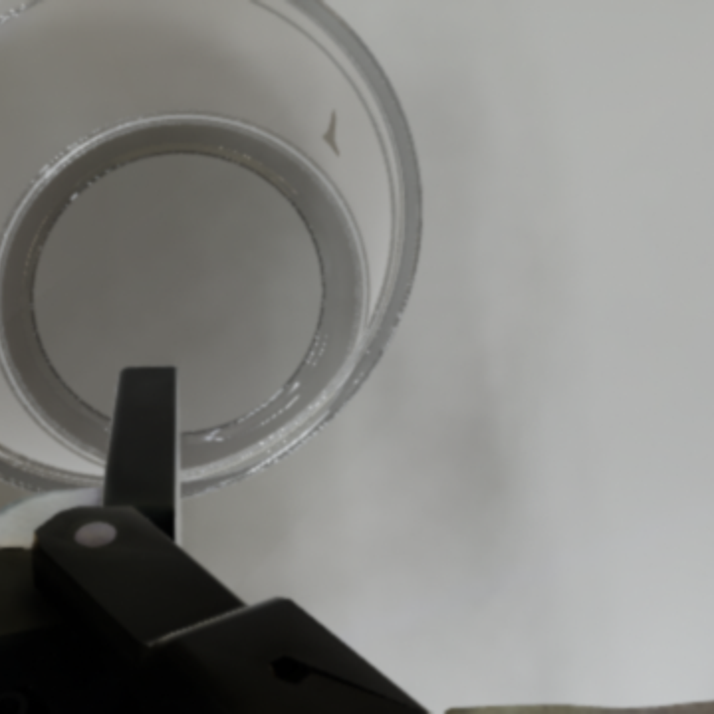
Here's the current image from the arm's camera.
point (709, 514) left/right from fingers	90 millimeters right
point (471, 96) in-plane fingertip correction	40 millimeters right and 2 millimeters up
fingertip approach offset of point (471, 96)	180 millimeters
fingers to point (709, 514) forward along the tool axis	112 millimeters
